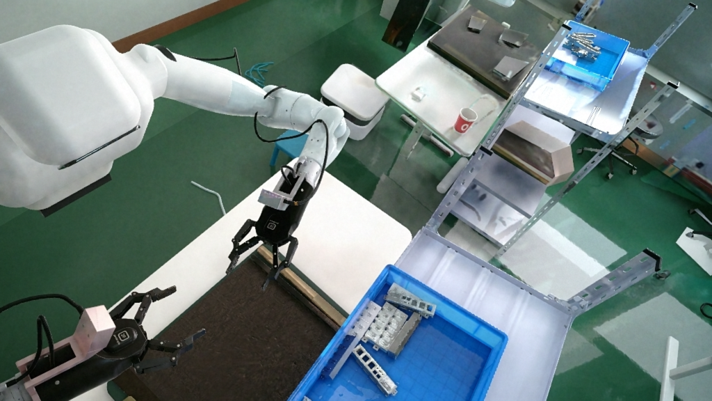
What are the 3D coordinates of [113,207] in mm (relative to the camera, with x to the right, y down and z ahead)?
(-1245, 34, 2127)

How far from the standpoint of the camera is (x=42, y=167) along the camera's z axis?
2.231 feet

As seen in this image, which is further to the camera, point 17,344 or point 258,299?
point 17,344

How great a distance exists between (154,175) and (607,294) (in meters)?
2.185

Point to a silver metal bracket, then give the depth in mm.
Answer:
[332, 367], 949 mm

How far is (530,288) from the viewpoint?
1176mm

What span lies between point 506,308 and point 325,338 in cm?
55.4

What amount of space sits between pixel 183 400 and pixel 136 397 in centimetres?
11.8

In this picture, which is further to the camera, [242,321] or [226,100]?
[242,321]

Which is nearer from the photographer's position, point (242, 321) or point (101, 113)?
point (101, 113)

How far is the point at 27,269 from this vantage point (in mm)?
1852

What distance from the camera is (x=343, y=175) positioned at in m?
2.619

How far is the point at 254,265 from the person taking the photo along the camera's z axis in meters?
1.390

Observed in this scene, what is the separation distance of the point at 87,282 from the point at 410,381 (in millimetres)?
1623

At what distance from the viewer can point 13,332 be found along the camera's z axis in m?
1.698

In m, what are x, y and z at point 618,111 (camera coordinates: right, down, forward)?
(1.230, -0.415, 1.940)

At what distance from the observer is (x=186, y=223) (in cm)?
216.7

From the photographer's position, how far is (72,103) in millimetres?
517
